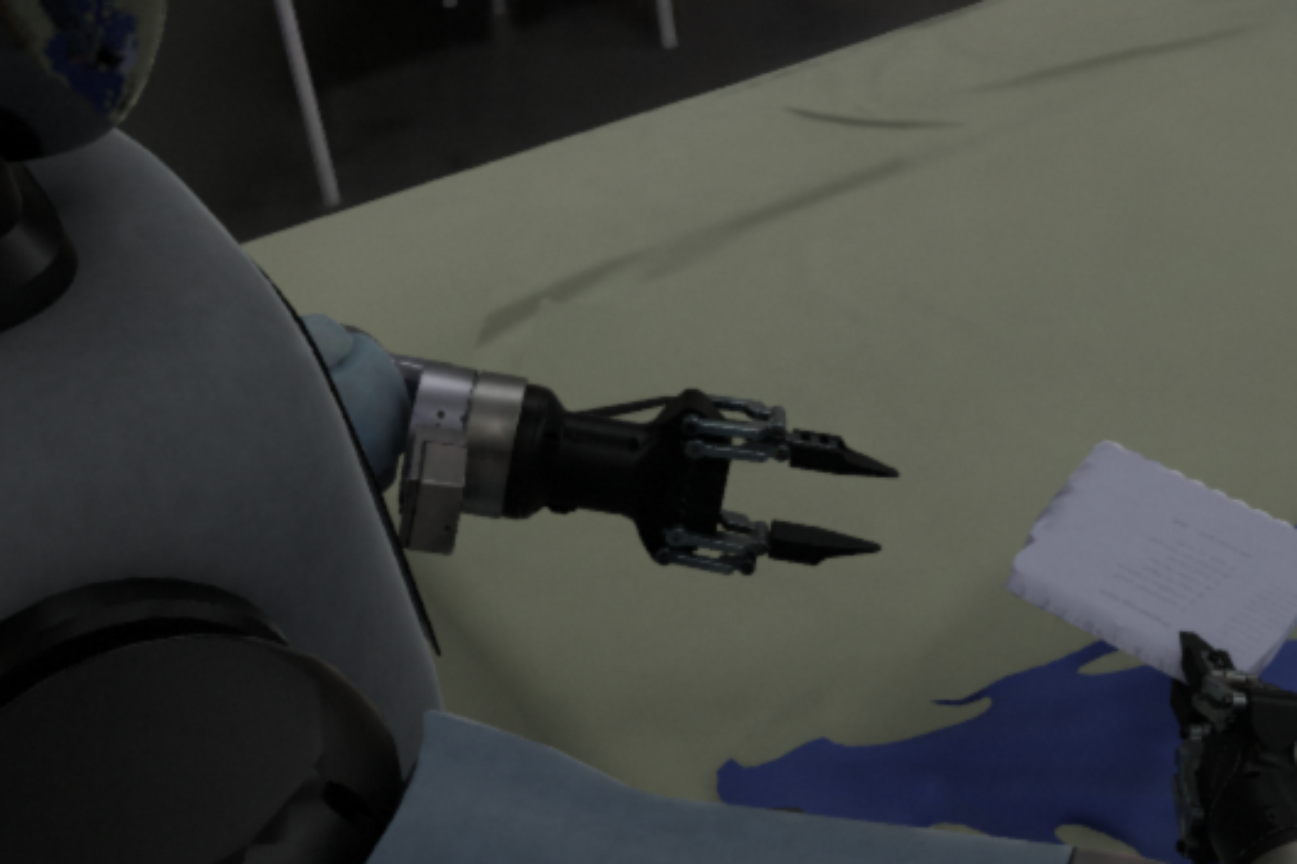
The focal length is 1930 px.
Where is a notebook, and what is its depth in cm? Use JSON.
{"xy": [1210, 549], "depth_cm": 105.1}
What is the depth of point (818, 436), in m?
1.023
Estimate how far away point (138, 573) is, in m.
0.464
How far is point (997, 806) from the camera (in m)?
1.072
